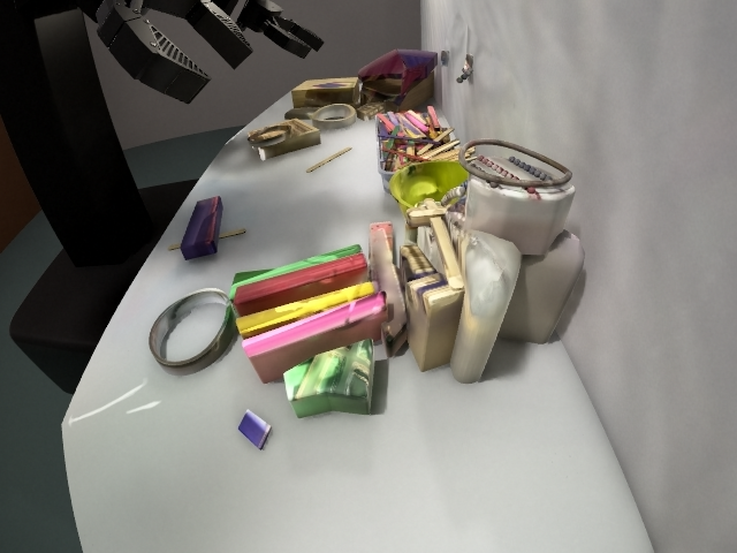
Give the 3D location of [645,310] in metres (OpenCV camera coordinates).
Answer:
(0.170, 0.021, 0.169)

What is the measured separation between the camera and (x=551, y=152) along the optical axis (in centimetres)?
25.8

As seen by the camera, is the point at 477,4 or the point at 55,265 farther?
the point at 55,265

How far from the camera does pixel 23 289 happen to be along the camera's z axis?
1.07 m

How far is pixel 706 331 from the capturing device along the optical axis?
0.12 m

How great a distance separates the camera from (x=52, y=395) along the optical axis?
2.307 feet

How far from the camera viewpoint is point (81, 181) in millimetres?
471

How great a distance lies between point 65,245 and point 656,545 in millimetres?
1000

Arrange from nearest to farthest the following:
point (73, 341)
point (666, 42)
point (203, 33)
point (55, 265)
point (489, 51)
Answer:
1. point (666, 42)
2. point (203, 33)
3. point (489, 51)
4. point (73, 341)
5. point (55, 265)

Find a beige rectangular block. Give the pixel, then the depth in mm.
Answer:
(425, 330), 232 mm

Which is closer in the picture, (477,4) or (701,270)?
(701,270)

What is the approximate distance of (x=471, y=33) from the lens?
1.362ft

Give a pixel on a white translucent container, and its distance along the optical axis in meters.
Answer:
(522, 259), 0.226 meters

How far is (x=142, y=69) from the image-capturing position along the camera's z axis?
0.549 feet

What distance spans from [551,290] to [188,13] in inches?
15.88

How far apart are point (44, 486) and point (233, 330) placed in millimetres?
877

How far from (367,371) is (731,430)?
229 millimetres

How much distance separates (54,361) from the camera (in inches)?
19.57

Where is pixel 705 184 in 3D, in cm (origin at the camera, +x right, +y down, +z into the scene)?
(16.5, -4.5, 11.2)
